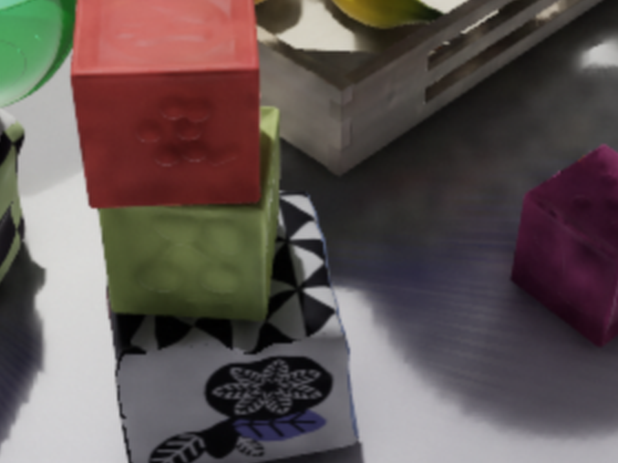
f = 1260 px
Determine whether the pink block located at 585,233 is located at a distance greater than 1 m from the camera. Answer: nope
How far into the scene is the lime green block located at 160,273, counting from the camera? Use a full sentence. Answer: The depth at the lime green block located at 160,273 is 0.427 m.
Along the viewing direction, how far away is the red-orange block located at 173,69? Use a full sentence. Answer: Along the camera's viewing axis, the red-orange block located at 173,69 is 0.365 m out.
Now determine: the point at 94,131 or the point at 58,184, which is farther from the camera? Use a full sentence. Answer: Out of the point at 94,131 and the point at 58,184, the one further from the camera is the point at 58,184.
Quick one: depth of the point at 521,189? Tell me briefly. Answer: The depth at the point at 521,189 is 0.614 m.
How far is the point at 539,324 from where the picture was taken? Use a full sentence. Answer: In camera coordinates, the point at 539,324 has a depth of 0.550 m.
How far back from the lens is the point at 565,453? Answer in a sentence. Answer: The distance from the camera to the point at 565,453 comes out to 0.500 m.
